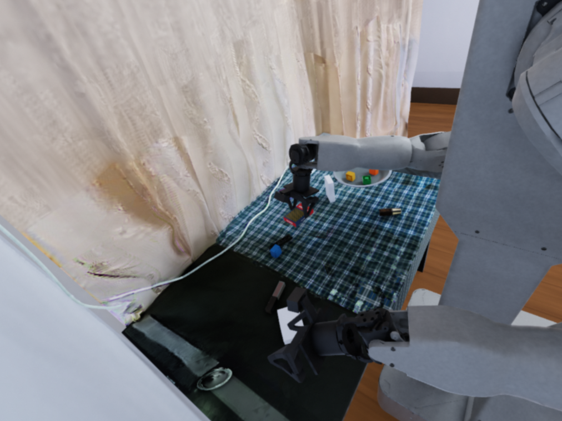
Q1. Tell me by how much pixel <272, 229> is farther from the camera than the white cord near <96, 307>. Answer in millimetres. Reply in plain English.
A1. The offset in depth of pixel <272, 229> relative to the white cord near <96, 307> is 307 mm.

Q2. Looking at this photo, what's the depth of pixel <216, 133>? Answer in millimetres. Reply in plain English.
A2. As far as I can tell, pixel <216, 133> is 937 mm from the camera.

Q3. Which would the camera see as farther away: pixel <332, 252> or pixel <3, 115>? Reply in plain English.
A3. Between pixel <332, 252> and pixel <3, 115>, the greater distance from the camera belongs to pixel <332, 252>.

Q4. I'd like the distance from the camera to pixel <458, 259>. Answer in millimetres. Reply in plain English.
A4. The depth of pixel <458, 259> is 646 mm.

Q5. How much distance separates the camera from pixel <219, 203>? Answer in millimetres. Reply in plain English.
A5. The range from the camera to pixel <219, 203> is 1035 mm.

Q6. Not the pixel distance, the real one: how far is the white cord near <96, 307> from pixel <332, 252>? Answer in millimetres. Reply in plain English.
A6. The Euclidean distance from the white cord near <96, 307> to pixel <332, 252> measures 690 mm.

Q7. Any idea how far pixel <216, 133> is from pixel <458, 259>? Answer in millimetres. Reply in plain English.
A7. The actual distance between pixel <216, 133> and pixel <458, 259> is close to 778 mm.

